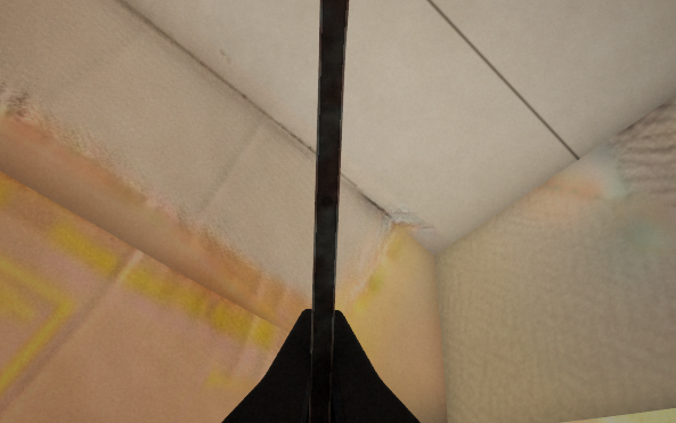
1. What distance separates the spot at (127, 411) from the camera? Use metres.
Around 0.178 m.
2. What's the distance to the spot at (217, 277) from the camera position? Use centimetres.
It's 23.0 cm away.
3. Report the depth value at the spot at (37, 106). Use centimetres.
Close to 21.7 cm.
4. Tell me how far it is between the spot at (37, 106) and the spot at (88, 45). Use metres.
I get 0.052 m.
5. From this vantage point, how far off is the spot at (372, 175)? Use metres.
Roughly 0.308 m.
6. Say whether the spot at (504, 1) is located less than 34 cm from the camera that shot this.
Yep.
